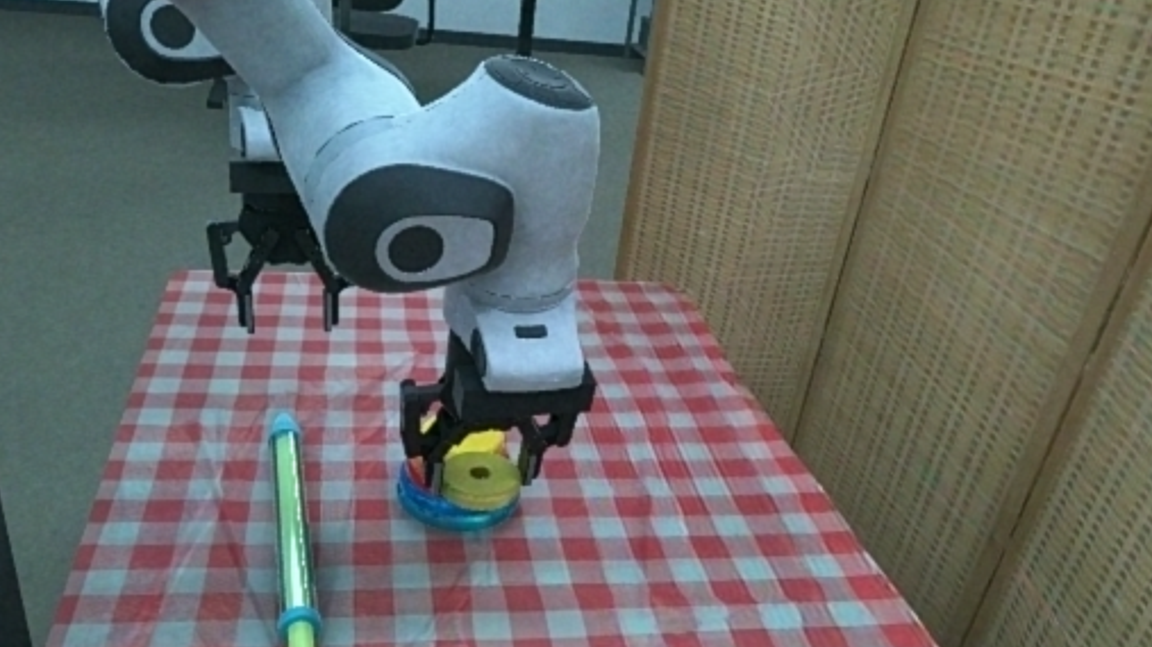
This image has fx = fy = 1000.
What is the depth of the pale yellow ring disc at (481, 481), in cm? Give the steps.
True size ≈ 6.2 cm
Opposite edges: (443, 481), (522, 481)
Size in pixels = 522 - 443 = 79 px
Distance from the camera = focal length · true size / size in pixels = 1000 · 6.2 / 79 = 78.5 cm
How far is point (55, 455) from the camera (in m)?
2.11
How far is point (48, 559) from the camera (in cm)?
183.6
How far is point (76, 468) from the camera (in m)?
2.08
